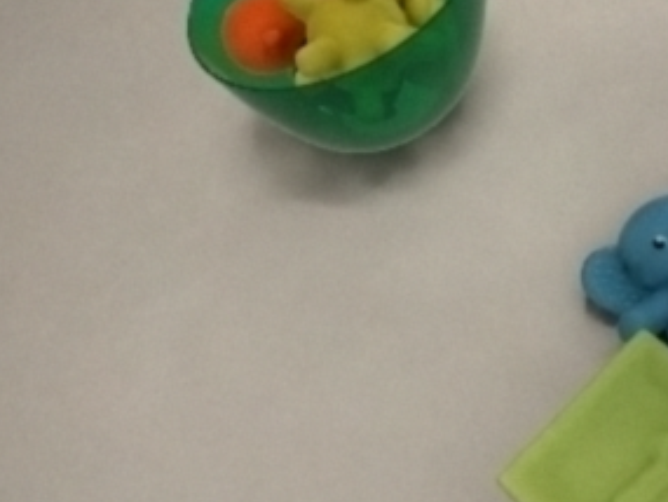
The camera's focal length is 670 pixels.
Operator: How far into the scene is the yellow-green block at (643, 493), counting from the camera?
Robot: 0.137 meters
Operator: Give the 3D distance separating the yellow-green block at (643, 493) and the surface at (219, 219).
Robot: 0.308 meters
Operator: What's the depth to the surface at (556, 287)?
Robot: 0.290 meters
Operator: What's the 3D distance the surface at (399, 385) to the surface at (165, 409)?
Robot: 0.125 meters
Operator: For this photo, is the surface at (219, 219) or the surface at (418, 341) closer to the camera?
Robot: the surface at (418, 341)
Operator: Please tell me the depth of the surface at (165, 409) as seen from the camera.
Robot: 0.351 meters
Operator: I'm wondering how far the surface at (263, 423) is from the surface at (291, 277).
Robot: 0.078 meters
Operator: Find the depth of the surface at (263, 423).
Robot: 0.321 meters
